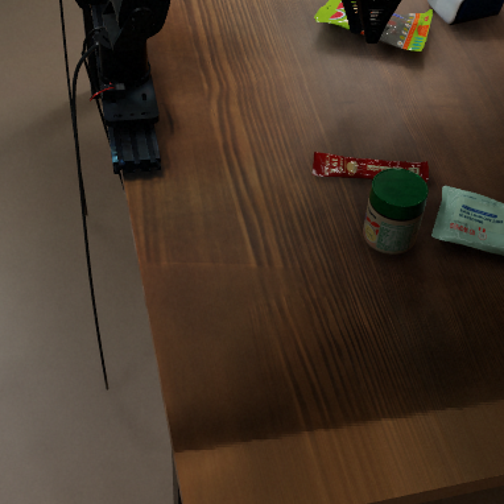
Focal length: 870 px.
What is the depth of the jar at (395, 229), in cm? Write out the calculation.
Real span ~ 6.4 cm
Edges: (364, 223), (417, 234)
Span in pixels = sqrt((417 - 364)**2 + (234 - 223)**2) = 54 px
Depth = focal length * real span / span in pixels = 870 * 6.4 / 54 = 103.1 cm
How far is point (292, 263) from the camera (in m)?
1.03
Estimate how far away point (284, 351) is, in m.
0.94
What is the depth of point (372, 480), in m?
0.84
